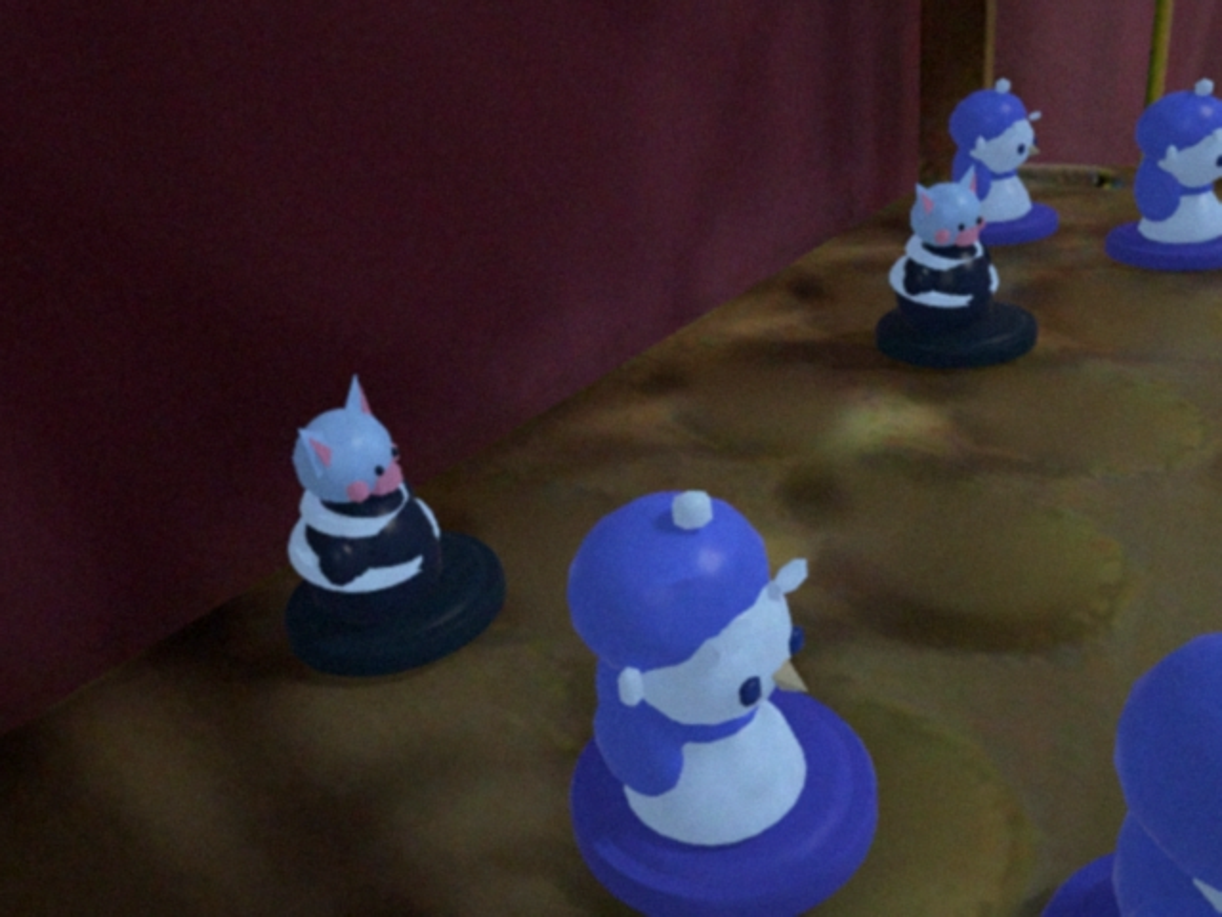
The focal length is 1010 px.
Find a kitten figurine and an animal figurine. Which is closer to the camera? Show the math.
Kitten figurine: pixel (953, 279), depth ≈ 27.6 cm
Animal figurine: pixel (688, 644), depth ≈ 12.3 cm
Comparison: 12.3 < 27.6
Closer: animal figurine
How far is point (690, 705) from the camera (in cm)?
12.6
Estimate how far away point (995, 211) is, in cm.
37.3
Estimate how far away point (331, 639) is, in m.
0.19
